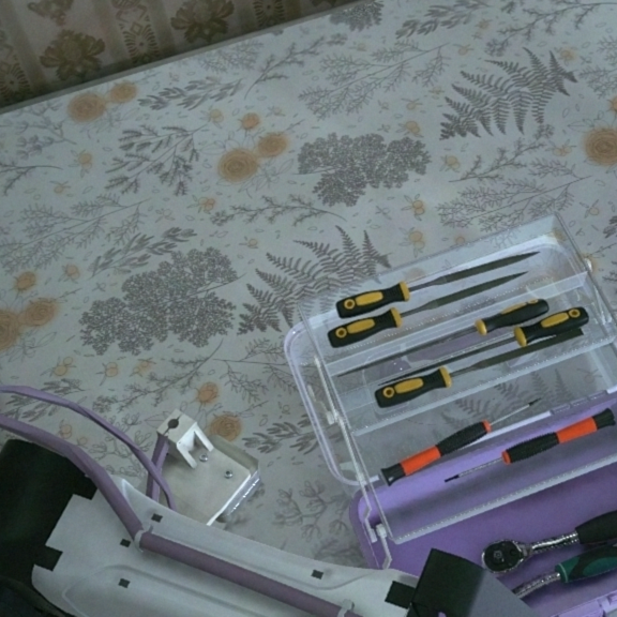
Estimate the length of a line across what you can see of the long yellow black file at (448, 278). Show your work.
Real span ≈ 17.5 cm
Edge pixels: (336, 311), (537, 253)
Span in the image = √((537 - 336)² + (311 - 253)²) = 209 px
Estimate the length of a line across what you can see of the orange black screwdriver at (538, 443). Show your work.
Real span ≈ 13.8 cm
Edge pixels: (451, 476), (613, 415)
Span in the image = √((613 - 451)² + (476 - 415)²) = 173 px
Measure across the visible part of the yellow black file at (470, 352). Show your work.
Real span ≈ 16.8 cm
Edge pixels: (387, 380), (587, 313)
Span in the image = √((587 - 387)² + (380 - 313)²) = 211 px
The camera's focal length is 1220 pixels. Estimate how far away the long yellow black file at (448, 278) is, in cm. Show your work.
Depth = focal length · real span / span in the image = 1220 · 17.5 / 209 = 102.2 cm
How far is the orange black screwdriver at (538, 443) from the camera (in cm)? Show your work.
Depth = focal length · real span / span in the image = 1220 · 13.8 / 173 = 97.3 cm
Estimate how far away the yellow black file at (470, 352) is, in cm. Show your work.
Depth = focal length · real span / span in the image = 1220 · 16.8 / 211 = 97.1 cm
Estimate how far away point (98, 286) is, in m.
1.15
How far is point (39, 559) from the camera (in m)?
0.57
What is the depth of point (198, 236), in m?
1.18
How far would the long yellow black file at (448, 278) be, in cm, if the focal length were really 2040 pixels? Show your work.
Depth = focal length · real span / span in the image = 2040 · 17.5 / 209 = 170.8 cm
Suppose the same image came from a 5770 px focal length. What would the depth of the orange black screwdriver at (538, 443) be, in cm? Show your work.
Depth = focal length · real span / span in the image = 5770 · 13.8 / 173 = 460.3 cm
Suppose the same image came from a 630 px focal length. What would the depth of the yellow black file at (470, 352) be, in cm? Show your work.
Depth = focal length · real span / span in the image = 630 · 16.8 / 211 = 50.2 cm
